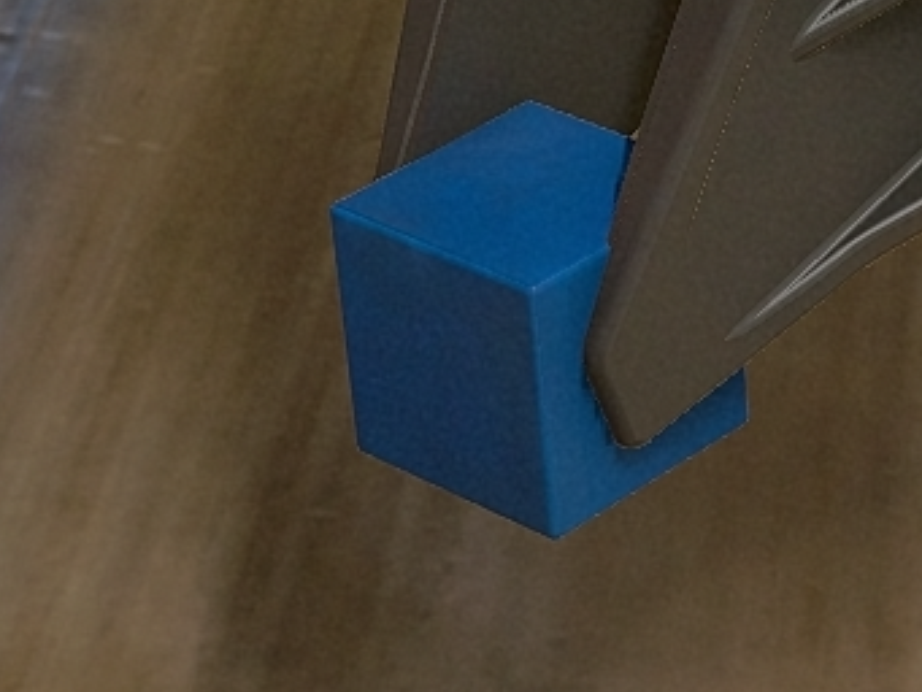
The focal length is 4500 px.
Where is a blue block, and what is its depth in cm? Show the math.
Location: (461, 339)
Edge pixels: (427, 157), (604, 510)
Span in the image = √((604 − 427)² + (510 − 157)²) = 395 px
Physical span ≈ 3.5 cm
Depth = focal length × physical span / span in the image = 4500 × 3.5 / 395 = 39.9 cm
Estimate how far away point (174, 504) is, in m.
0.505
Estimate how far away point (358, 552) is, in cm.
49.7
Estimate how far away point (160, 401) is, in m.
0.523
